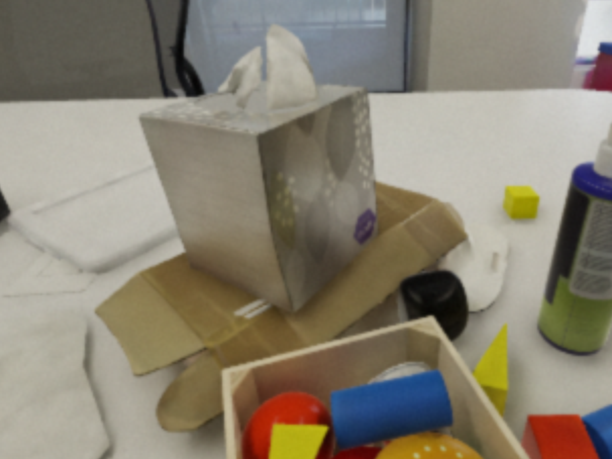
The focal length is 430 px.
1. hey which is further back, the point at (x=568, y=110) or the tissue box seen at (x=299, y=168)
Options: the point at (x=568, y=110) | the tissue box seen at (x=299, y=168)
the point at (x=568, y=110)
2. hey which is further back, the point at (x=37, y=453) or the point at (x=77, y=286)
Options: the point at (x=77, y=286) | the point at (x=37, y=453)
the point at (x=77, y=286)
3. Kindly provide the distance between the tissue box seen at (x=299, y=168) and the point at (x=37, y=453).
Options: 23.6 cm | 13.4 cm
23.6 cm
